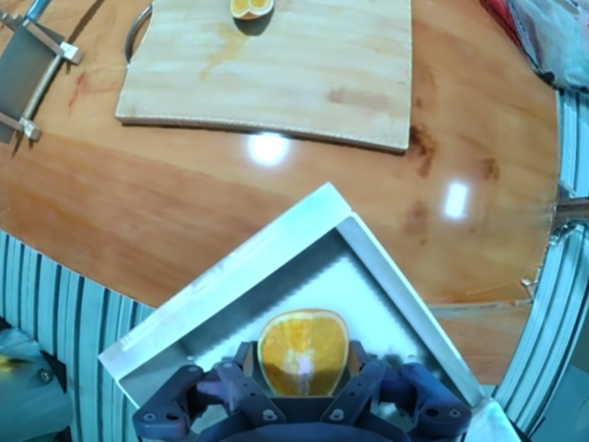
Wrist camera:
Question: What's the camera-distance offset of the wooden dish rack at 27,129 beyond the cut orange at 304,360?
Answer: It's 12.2 centimetres farther away.

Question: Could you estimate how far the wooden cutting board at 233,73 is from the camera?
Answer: The depth is 29.0 centimetres.

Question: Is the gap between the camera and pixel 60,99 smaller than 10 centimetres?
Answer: no

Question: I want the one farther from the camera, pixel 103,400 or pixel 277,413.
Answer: Pixel 103,400 is further away.

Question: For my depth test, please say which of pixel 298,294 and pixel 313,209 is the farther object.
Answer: My answer is pixel 298,294.

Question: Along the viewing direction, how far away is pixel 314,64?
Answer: About 28.9 centimetres from the camera.

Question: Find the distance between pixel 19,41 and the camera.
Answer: Pixel 19,41 sits about 22.6 centimetres away.

